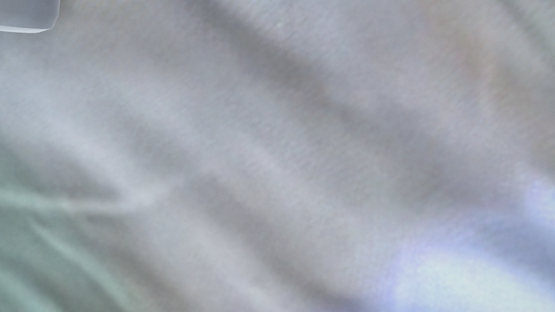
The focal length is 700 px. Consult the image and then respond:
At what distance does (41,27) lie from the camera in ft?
0.559

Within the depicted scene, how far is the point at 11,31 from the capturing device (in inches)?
6.49

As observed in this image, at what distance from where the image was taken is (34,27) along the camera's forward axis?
168mm

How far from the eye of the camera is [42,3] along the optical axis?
0.167m

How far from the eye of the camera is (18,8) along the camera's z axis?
6.33 inches

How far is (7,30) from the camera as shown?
16.4 cm

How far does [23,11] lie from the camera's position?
162mm

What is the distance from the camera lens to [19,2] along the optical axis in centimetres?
16.1

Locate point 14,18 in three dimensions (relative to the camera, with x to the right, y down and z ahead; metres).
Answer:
(-0.061, -0.032, 0.161)

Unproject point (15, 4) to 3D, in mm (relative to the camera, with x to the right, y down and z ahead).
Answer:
(-60, -35, 160)

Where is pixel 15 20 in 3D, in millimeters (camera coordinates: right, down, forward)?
(-60, -31, 162)

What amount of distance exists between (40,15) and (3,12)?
0.41 inches

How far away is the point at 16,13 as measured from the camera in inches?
6.33
